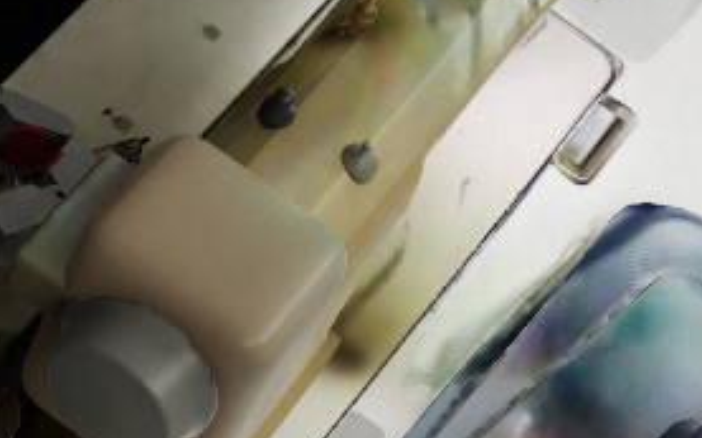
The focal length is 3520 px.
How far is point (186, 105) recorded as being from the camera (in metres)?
2.206

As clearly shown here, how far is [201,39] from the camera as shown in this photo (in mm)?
2241

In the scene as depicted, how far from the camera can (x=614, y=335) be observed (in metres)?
2.165

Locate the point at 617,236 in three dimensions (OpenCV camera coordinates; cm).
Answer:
(16.8, 1.1, 222.4)

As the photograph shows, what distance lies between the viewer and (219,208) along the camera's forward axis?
1.867 metres

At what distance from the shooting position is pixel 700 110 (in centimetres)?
233.6

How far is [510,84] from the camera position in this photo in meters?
2.298

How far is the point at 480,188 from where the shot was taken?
2240mm

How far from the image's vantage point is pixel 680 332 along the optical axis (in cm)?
218.0

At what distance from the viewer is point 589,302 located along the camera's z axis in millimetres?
2189
